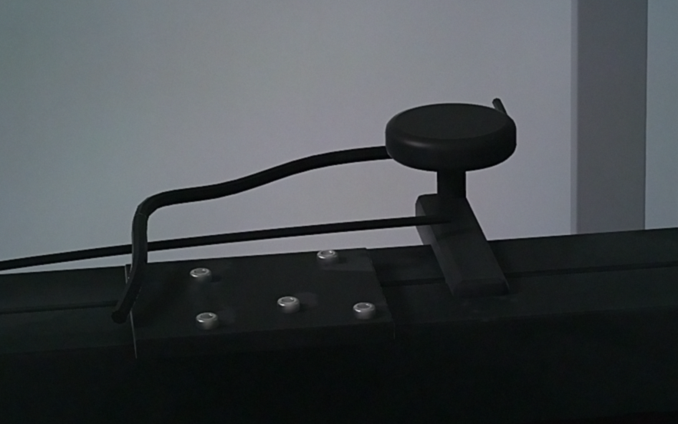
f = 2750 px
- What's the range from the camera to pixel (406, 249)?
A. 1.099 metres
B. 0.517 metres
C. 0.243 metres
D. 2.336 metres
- A
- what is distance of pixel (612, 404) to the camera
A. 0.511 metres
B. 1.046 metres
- B
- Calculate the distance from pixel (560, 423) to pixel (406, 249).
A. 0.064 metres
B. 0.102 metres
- B
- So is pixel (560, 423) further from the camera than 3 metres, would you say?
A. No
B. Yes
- A
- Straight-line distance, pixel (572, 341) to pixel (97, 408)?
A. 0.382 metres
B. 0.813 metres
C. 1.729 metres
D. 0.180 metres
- D
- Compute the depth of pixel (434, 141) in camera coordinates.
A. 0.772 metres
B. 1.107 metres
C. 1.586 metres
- B
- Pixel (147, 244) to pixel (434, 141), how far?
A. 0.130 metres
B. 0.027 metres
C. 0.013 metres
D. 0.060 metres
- A
